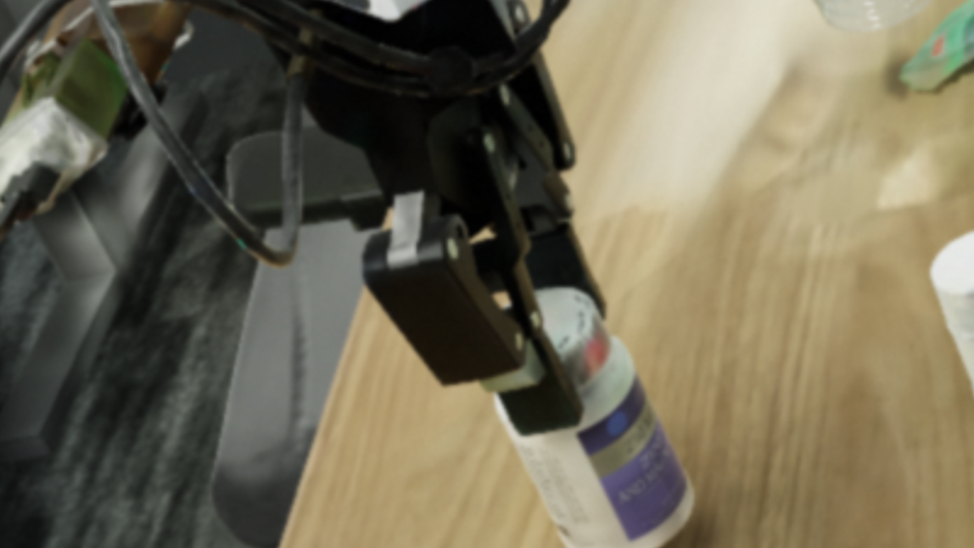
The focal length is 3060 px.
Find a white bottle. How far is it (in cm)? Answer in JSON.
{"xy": [619, 493], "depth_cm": 97.0}
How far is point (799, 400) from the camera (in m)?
1.041
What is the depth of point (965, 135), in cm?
112.6
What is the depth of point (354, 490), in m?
1.101
